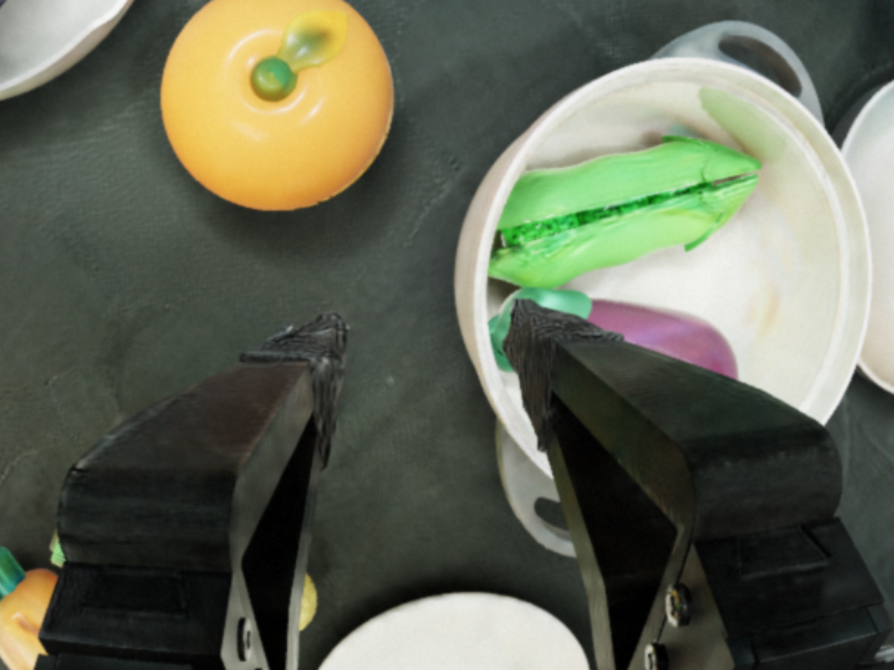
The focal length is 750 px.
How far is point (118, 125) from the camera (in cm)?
20.9
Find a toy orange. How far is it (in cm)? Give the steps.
Pixel: (307, 122)
Edge pixels: (160, 95), (391, 95)
Size in pixels = 391 − 160 = 231 px
Real size ≈ 5.6 cm
Distance = focal length × real size ÷ size in pixels = 750 × 5.6 ÷ 231 = 18.2 cm
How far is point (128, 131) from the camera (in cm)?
21.0
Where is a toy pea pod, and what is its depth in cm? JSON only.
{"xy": [578, 180], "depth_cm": 20.4}
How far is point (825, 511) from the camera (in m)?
0.073
